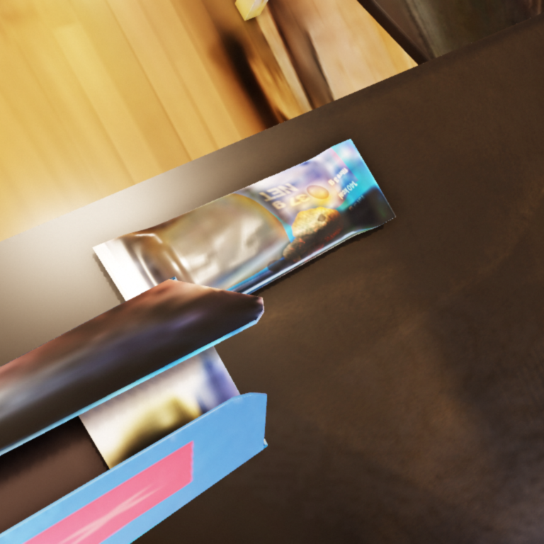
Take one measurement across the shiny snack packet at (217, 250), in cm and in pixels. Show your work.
Actual size ≈ 13.3 cm
Endpoints: (120, 292), (377, 183)
Size in the image = sqrt((377 - 120)^2 + (292 - 183)^2) = 279 px
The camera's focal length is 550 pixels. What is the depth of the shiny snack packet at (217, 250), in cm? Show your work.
Depth = focal length * actual size / size in the image = 550 * 13.3 / 279 = 26.2 cm
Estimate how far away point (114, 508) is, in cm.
8.4
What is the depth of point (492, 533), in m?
0.304
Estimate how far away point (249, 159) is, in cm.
26.6
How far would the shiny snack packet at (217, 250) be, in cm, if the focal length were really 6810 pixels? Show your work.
Depth = focal length * actual size / size in the image = 6810 * 13.3 / 279 = 324.6 cm
